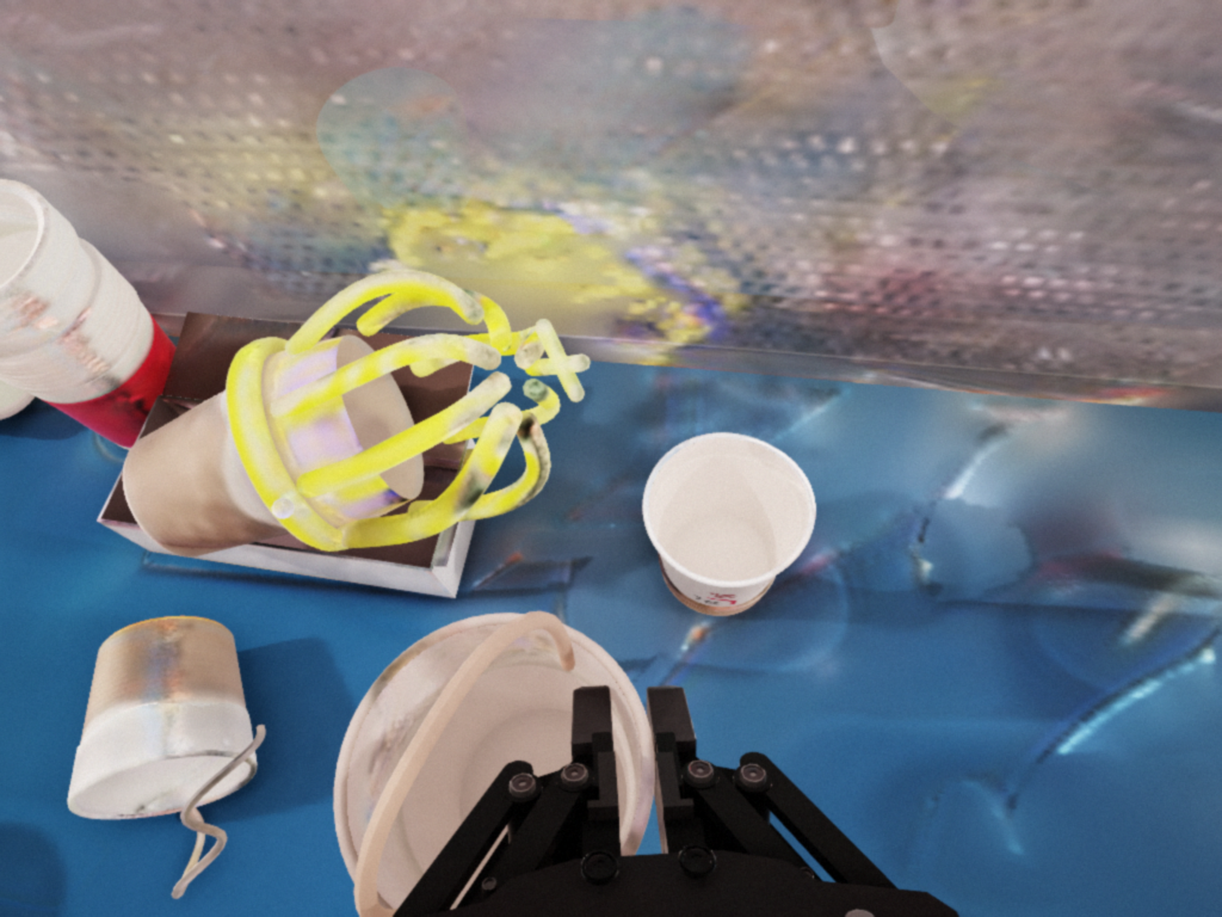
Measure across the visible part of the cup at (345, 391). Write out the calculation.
Physical span ≈ 10.0 cm
Endpoints: (320, 308), (393, 544)
Span in the image = √((393 − 320)² + (544 − 308)²) = 247 px
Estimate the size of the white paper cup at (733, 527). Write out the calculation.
Physical span ≈ 6.8 cm
Endpoints: (659, 460), (781, 571)
Span in the image = √((781 − 659)² + (571 − 460)²) = 165 px
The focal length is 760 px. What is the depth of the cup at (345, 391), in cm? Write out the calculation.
Distance from the camera = focal length × physical span ÷ span in the image = 760 × 10.0 ÷ 247 = 30.8 cm
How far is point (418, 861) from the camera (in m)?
0.175
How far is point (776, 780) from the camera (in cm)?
14.4
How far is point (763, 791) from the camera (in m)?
0.141
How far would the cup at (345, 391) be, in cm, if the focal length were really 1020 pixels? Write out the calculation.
Distance from the camera = focal length × physical span ÷ span in the image = 1020 × 10.0 ÷ 247 = 41.3 cm
